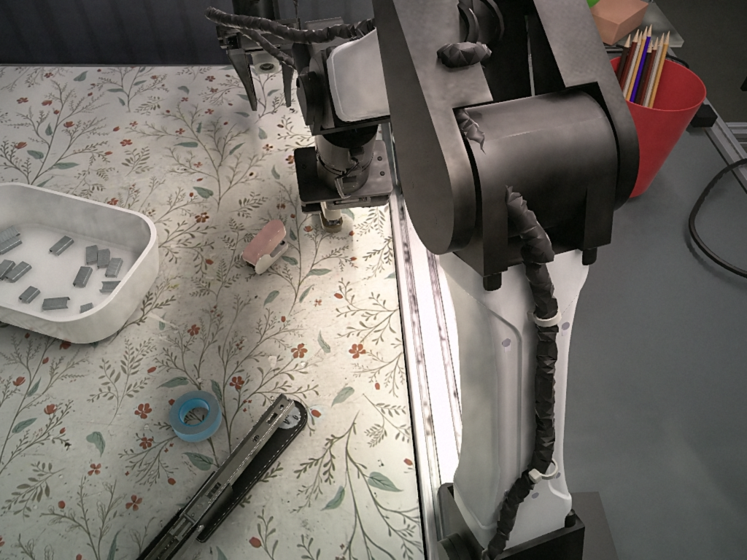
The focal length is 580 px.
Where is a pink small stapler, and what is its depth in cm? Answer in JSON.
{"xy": [260, 254], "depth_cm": 69.2}
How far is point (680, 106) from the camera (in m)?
0.779
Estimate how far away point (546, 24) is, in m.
0.257
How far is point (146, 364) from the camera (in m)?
0.629
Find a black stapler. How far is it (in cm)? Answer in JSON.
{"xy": [192, 518], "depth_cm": 50.4}
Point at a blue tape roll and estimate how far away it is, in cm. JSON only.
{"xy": [193, 434], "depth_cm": 56.1}
